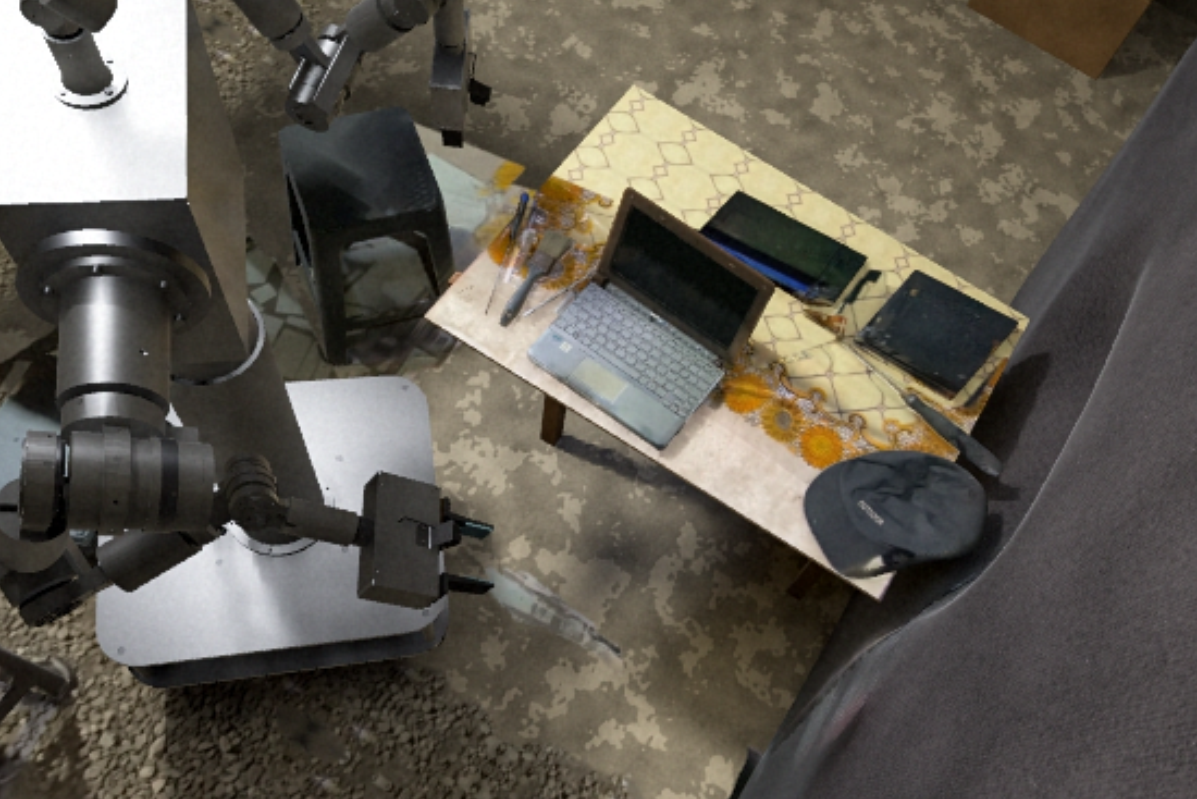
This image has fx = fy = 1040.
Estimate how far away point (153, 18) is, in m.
1.04
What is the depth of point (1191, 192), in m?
1.54
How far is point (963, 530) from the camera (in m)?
1.59
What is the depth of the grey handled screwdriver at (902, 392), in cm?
167.9
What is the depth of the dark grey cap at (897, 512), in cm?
165.7
